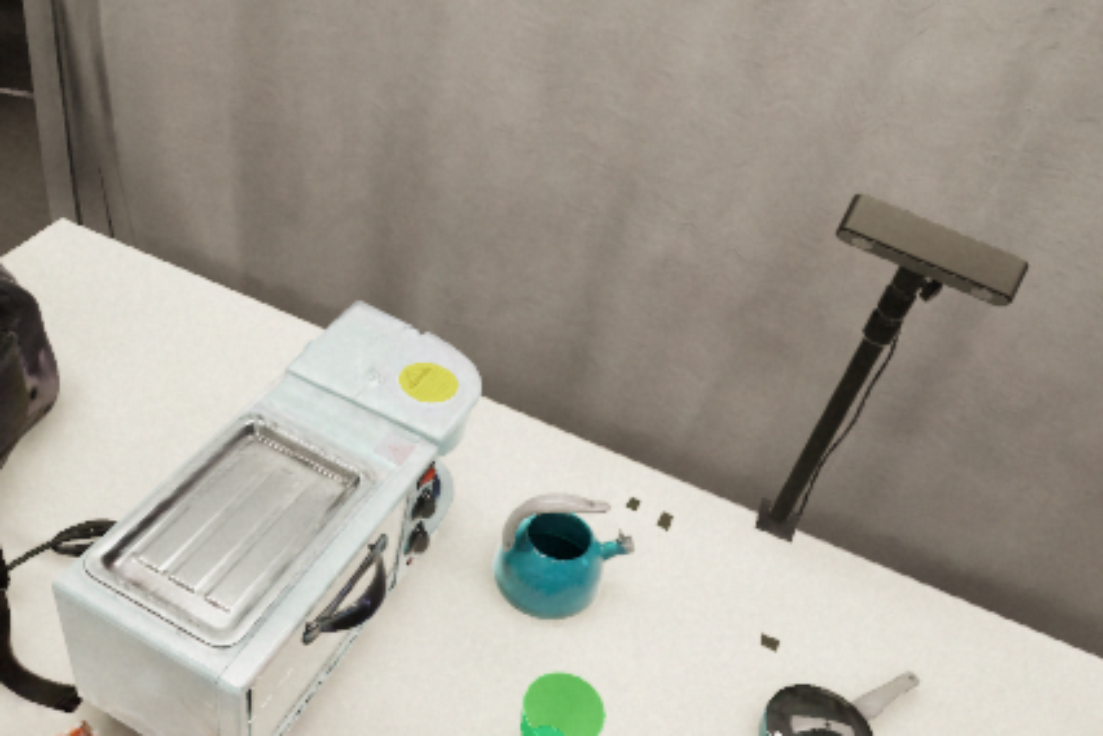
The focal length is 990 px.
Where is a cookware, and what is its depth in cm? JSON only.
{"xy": [811, 721], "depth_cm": 97.6}
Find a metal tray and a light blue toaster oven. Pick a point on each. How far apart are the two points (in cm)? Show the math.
Metal tray: pixel (247, 522), depth ≈ 85.7 cm
Light blue toaster oven: pixel (148, 680), depth ≈ 80.3 cm
Difference in the image plane ≈ 14.2 cm
Depth difference = 85.7 − 80.3 = 5.4 cm
Distance = √(difference in the image plane² + depth difference²) = √(14.2² + 5.4²) = 15.2 cm
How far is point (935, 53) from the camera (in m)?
1.21
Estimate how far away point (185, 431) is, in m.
1.19
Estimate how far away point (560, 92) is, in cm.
139.5
